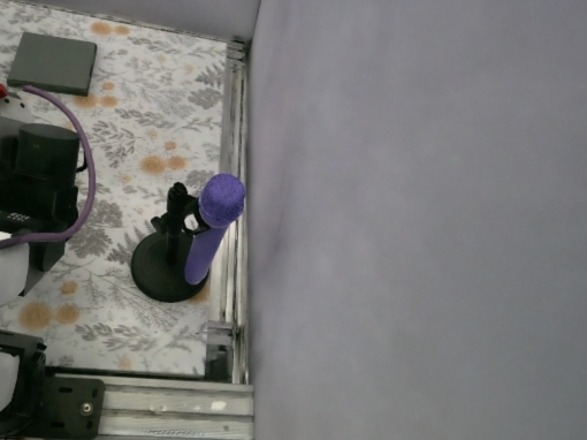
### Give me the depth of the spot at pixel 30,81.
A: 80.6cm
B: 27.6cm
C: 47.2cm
A

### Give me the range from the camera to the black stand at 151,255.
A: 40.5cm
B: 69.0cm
B

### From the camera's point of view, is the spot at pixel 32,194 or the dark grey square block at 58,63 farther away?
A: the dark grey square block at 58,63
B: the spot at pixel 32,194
A

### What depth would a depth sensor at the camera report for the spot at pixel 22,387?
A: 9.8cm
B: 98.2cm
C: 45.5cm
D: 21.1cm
C

